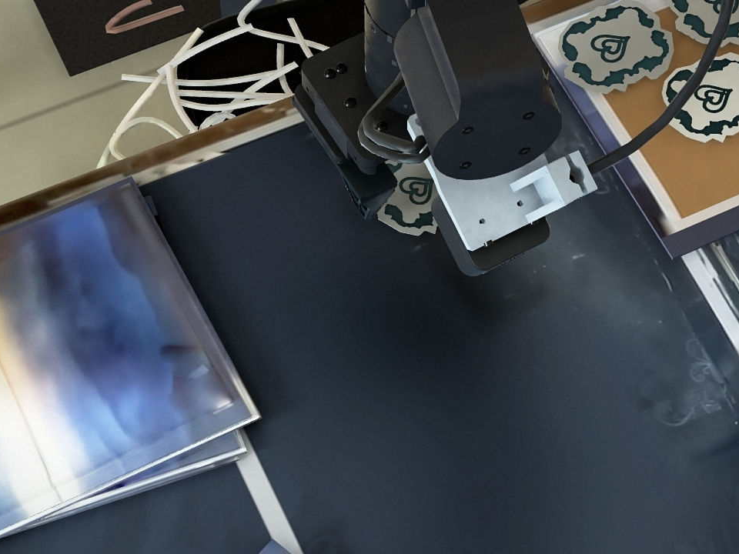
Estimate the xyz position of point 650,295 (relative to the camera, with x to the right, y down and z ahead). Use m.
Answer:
(0.141, 0.009, 1.096)

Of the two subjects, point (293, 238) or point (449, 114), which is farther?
point (293, 238)

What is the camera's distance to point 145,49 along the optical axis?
6.455 feet

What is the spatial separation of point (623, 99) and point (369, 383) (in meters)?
0.213

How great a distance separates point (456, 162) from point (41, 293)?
267 millimetres

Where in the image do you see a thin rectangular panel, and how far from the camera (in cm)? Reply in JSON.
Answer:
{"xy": [234, 442], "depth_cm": 104.8}

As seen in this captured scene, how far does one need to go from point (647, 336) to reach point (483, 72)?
0.833 ft

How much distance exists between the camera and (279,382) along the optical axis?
3.515 feet

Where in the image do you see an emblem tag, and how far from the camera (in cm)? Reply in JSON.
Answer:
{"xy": [633, 54], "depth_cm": 116.2}

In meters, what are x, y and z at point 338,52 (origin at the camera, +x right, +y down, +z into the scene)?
(-0.015, -0.106, 1.031)

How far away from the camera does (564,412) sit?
1.064m

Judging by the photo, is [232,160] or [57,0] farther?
[57,0]

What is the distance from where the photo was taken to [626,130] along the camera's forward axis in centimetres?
114.1

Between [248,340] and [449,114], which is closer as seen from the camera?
[449,114]

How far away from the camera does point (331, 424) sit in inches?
41.74

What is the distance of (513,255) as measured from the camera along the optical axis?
0.998 meters

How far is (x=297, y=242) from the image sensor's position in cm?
111.0

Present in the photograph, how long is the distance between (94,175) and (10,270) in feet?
0.239

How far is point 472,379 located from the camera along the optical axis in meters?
1.072
